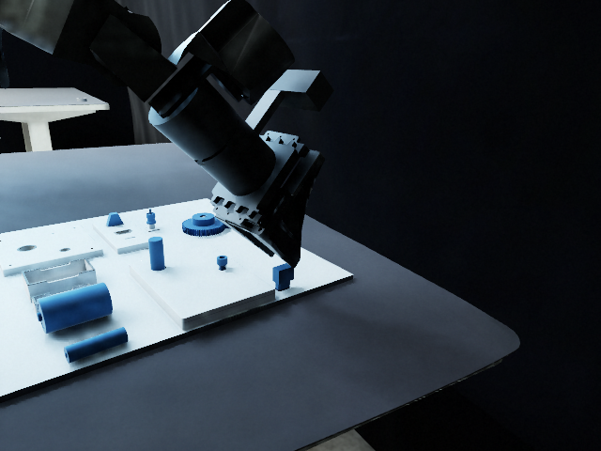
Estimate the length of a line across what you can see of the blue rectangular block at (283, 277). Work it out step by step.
Real size ~ 2.9 cm
Opposite edges: (283, 264), (283, 290)
Size in the image = 290 - 264 = 26 px
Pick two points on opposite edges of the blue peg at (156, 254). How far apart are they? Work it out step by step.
Real size ~ 3.8 cm
Opposite edges: (155, 236), (158, 270)
Size in the image = sqrt((158 - 155)**2 + (270 - 236)**2) = 34 px
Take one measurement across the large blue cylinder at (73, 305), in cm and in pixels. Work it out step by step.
Real size ~ 3.2 cm
Opposite edges: (69, 290), (78, 324)
Size in the image = sqrt((78 - 69)**2 + (324 - 290)**2) = 35 px
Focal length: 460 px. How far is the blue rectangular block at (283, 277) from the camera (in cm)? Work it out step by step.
Depth = focal length * real size / size in the image = 460 * 2.9 / 26 = 51.3 cm
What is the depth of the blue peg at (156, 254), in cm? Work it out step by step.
Depth = focal length * real size / size in the image = 460 * 3.8 / 34 = 51.4 cm
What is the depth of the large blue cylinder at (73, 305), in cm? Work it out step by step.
Depth = focal length * real size / size in the image = 460 * 3.2 / 35 = 42.1 cm
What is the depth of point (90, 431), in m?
0.325
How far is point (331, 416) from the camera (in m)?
0.345
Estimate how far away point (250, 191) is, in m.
0.425
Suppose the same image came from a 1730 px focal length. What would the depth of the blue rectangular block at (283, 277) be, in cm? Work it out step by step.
Depth = focal length * real size / size in the image = 1730 * 2.9 / 26 = 193.0 cm
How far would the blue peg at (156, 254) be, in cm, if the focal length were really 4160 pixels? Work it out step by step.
Depth = focal length * real size / size in the image = 4160 * 3.8 / 34 = 464.9 cm
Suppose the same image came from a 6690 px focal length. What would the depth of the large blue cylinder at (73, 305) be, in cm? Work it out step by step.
Depth = focal length * real size / size in the image = 6690 * 3.2 / 35 = 611.7 cm
